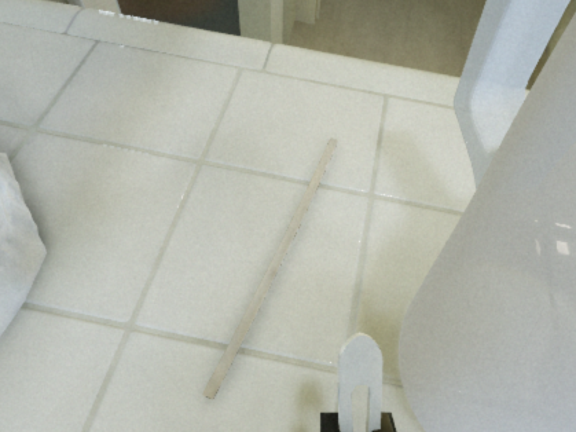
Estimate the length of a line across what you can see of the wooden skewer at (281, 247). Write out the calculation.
Actual span ≈ 17.5 cm
Opposite edges: (207, 397), (336, 139)
Apparent span = √((336 − 207)² + (397 − 139)²) = 288 px
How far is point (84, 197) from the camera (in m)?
0.270
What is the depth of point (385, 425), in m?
0.132
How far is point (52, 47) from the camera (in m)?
0.337
